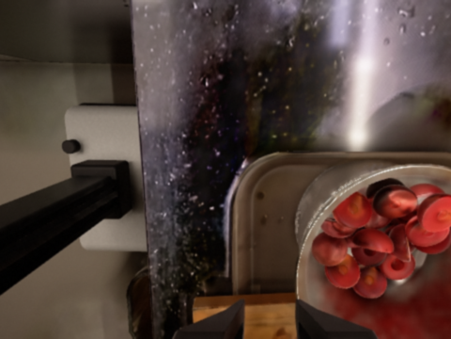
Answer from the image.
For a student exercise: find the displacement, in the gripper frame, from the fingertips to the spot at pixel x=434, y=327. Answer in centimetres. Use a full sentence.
For the tool tip to get to the spot at pixel x=434, y=327, move it 15.3 centimeters to the right, 6.7 centimeters down and 8.0 centimeters forward.
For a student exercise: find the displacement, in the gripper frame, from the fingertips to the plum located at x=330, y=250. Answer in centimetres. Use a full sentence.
For the tool tip to get to the plum located at x=330, y=250, move it 5.9 centimeters to the right, 0.0 centimeters up and 9.5 centimeters forward.
